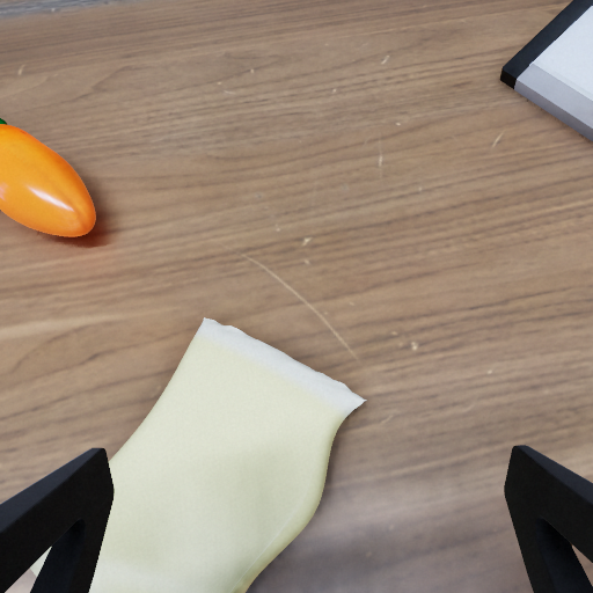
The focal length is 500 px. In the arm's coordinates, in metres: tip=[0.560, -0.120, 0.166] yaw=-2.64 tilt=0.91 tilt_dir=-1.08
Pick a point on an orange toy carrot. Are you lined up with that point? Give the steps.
Orange toy carrot: pixel (52, 199)
Spot straight below the gripper: (304, 501)
Error right in the image ~ -0.110 m
Error up in the image ~ 0.123 m
Image right, in the arm's axes = (cos(yaw), sin(yaw)) = (cos(-2.64), sin(-2.64)) = (-0.877, -0.481)
Image up, in the arm's axes = (-sin(yaw), cos(yaw)) = (0.481, -0.877)
Move = error right * image right + error up * image up = -0.110 * (-0.877, -0.481) + 0.123 * (0.481, -0.877) = (0.156, -0.055) m
Target = tip + move = (0.560, -0.120) + (0.156, -0.055) = (0.716, -0.175) m
Length of the move = sqrt(0.156**2 + (-0.055)**2) = 0.165 m
Lined up (within 0.02 m)? 0.165 >= 0.02, so no
